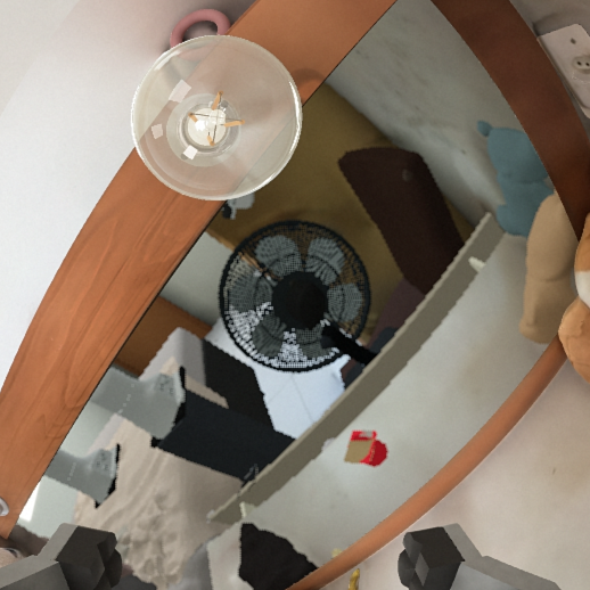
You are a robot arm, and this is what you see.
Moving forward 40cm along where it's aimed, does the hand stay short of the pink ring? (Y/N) N
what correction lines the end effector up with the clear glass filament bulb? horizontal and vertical left by 0.8cm, then up by 12.0cm
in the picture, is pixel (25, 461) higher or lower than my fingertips higher
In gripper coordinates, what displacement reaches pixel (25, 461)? left by 25.2cm, then down by 13.4cm, then forward by 23.1cm
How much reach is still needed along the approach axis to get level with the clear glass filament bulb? about 3.0cm
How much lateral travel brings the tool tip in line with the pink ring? left by 3.5cm
